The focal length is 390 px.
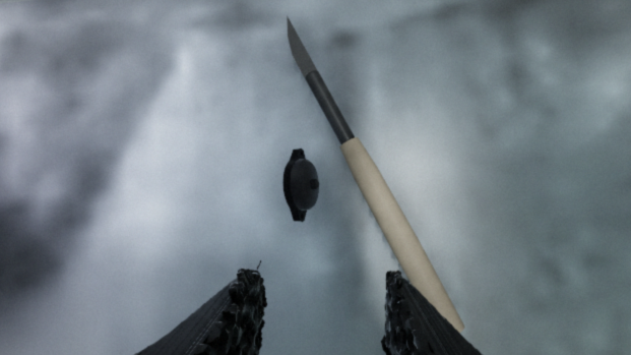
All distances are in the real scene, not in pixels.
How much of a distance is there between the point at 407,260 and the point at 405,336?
6.7 centimetres

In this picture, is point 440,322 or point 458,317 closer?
point 440,322

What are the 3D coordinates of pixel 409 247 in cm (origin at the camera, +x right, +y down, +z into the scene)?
(3.3, 2.4, 13.8)

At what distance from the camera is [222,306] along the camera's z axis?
75 mm

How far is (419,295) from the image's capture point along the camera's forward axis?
3.20 inches

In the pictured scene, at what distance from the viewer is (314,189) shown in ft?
0.470

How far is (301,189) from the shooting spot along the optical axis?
0.441 ft

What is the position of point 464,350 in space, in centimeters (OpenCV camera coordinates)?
(2.3, 2.6, 6.0)

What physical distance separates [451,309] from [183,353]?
10.4cm

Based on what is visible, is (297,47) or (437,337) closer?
(437,337)

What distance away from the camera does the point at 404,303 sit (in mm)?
77

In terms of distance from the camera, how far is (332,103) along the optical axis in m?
0.148

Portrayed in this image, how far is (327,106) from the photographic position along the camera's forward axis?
148 millimetres

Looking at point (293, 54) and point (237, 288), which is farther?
point (293, 54)

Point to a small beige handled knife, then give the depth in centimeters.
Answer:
(414, 259), 13.7 centimeters

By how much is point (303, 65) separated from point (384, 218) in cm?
6.6

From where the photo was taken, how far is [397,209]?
0.141 meters
